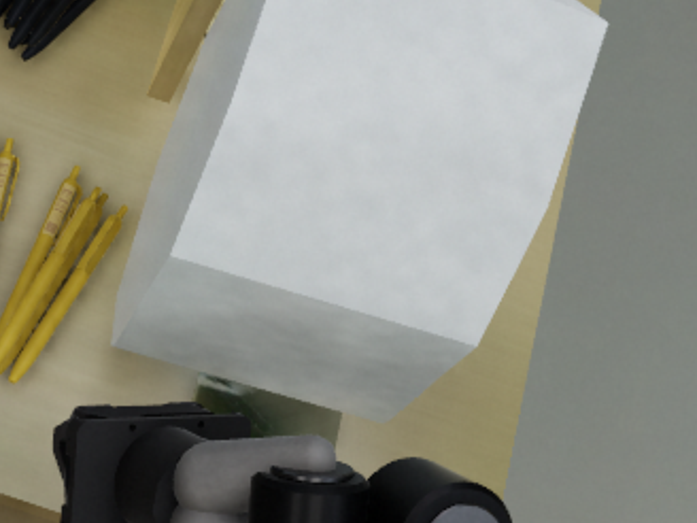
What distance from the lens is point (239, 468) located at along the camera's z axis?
2.990 feet

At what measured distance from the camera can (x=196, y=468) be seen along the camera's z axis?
919mm

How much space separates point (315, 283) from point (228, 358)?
127mm

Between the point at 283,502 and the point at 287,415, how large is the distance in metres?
0.349

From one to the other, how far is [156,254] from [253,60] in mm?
156

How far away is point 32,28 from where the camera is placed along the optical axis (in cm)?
126.3

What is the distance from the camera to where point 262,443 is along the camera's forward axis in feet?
3.003

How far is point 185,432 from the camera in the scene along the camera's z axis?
3.173 feet

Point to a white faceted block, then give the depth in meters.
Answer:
(319, 298), 0.975 meters

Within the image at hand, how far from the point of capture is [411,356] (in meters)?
1.024

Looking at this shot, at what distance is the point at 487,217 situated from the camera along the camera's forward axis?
37.59 inches

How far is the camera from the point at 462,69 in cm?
94.2

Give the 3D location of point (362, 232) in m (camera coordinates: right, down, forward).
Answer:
(0.007, -0.015, 0.956)

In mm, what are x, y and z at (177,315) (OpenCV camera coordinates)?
(-94, 30, 1033)

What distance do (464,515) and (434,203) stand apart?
6.36 inches

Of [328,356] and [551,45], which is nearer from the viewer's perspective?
[551,45]

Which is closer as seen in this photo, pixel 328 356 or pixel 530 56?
pixel 530 56
